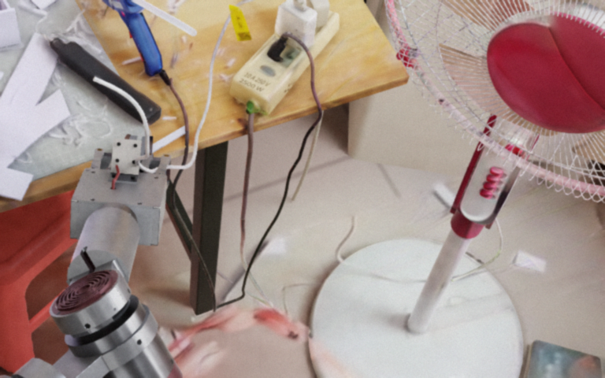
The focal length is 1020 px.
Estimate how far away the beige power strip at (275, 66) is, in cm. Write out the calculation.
Actual size ≈ 9.3 cm
Edges: (244, 103), (293, 47)
Size in the image = √((293 − 244)² + (103 − 47)²) = 74 px
Depth = focal length × actual size ÷ size in the image = 1020 × 9.3 ÷ 74 = 128.2 cm
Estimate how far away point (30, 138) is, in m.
1.136
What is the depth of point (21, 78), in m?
1.178
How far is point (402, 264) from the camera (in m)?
1.903
